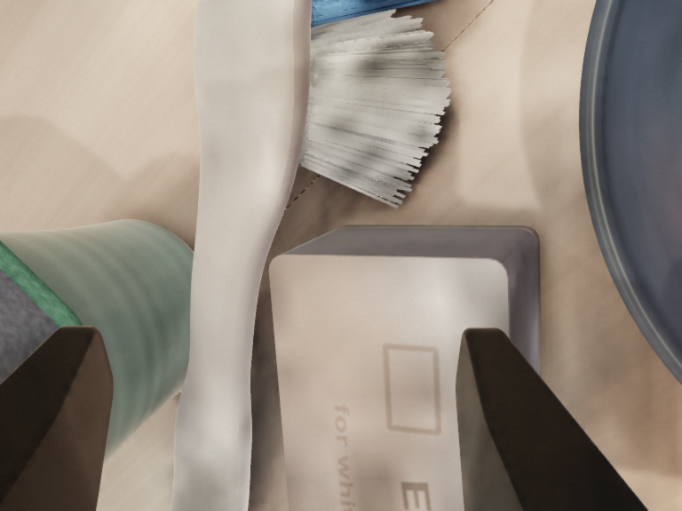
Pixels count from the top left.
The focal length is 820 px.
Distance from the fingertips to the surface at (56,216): 20.3 centimetres.
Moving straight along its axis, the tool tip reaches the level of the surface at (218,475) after 7.6 centimetres.
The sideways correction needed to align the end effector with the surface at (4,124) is 10.6 centimetres left.
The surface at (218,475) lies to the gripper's left.
